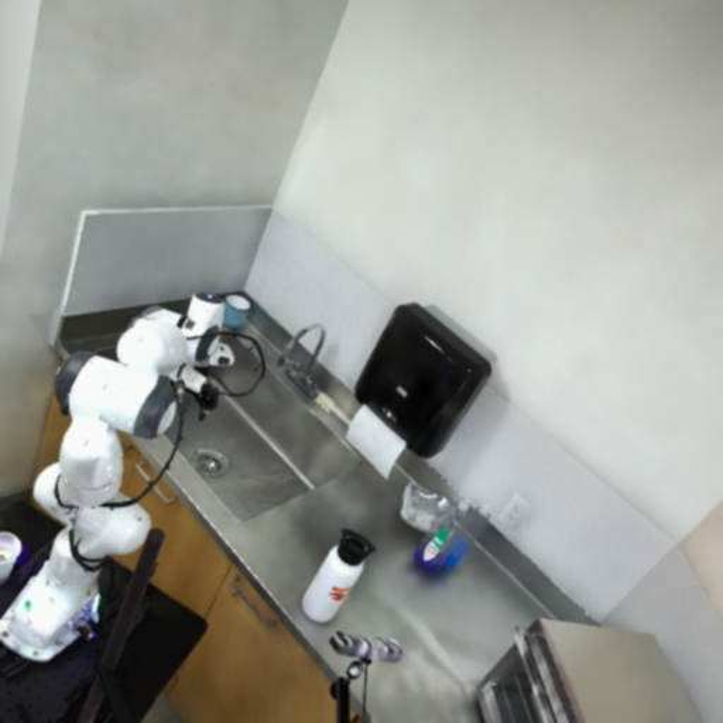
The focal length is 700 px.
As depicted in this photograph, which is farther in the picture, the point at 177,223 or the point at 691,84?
the point at 177,223

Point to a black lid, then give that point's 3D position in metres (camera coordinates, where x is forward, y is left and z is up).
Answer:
(357,542), at (1.717, 0.009, -0.444)

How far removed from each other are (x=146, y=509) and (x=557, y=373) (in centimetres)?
129.2

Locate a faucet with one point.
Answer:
(301,380)

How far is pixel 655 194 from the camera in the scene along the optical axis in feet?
5.707

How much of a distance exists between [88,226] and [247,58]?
2.221 feet

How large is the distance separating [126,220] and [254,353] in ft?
2.313

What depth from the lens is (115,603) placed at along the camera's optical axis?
66.33 inches

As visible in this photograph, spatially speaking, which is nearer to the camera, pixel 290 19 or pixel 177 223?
pixel 290 19

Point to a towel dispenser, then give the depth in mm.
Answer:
[427,401], 2050 mm

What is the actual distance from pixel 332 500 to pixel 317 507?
2.69 inches

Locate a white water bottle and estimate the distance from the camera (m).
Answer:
[325,606], 1.746 m

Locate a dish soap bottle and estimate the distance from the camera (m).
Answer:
(429, 561), 2.054 m

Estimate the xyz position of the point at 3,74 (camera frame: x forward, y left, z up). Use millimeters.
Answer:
(1716, 876, 703)

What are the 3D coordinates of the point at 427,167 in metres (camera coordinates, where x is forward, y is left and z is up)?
(2.131, -0.199, 0.590)

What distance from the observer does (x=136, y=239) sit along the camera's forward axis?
2182 millimetres

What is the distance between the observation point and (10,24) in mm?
1654

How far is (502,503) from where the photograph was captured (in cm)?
218.3

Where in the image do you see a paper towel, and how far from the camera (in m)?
[379, 444], 2.187 m

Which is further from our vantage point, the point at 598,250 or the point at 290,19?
the point at 290,19

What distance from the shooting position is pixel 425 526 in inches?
87.80

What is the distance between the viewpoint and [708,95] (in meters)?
1.628

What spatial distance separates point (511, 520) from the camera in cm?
216.5
